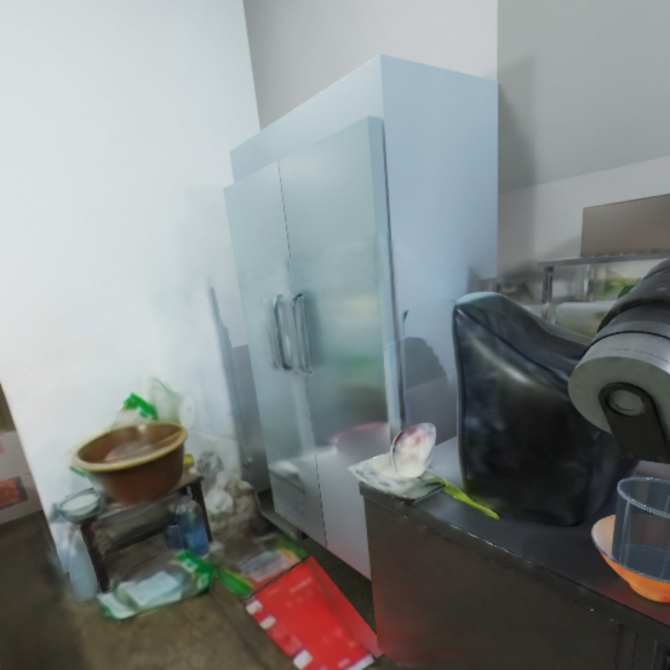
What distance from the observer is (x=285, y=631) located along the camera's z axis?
5.336ft

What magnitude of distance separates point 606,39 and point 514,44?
29.3cm

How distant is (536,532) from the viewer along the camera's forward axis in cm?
93.9

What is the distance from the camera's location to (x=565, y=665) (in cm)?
81.2

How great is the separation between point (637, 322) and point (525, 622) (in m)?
0.83

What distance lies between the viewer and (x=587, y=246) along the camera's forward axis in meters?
1.25

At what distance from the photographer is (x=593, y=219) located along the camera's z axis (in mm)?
1236

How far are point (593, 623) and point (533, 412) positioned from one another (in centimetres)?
41.3

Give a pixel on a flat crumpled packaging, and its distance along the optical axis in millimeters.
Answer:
[247, 585], 1934 millimeters

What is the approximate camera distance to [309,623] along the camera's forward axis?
1663mm

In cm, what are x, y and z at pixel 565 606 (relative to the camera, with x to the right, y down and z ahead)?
(45.1, 55.0, 79.9)

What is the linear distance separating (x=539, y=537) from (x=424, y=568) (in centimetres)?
32.8

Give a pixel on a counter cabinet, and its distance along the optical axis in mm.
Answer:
(526, 636), 875 mm

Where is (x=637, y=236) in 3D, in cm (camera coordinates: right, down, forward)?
(73.4, -20.5, 116.1)

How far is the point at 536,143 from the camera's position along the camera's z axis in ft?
5.26

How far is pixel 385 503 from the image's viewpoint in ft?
3.84
